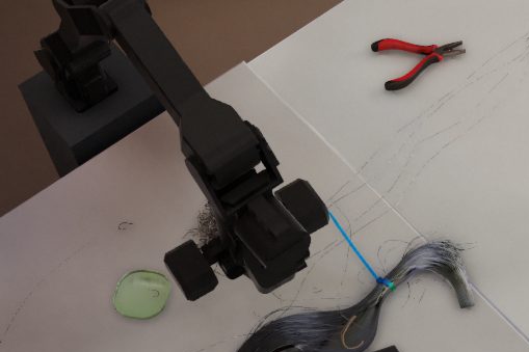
(1) Is the width of the green shallow dish above 0.1 feet?
Solution: Yep.
(2) What's the camera's distance to the green shallow dish in feet? No need to be exact. Say it as you would aloud.
Solution: Six feet.
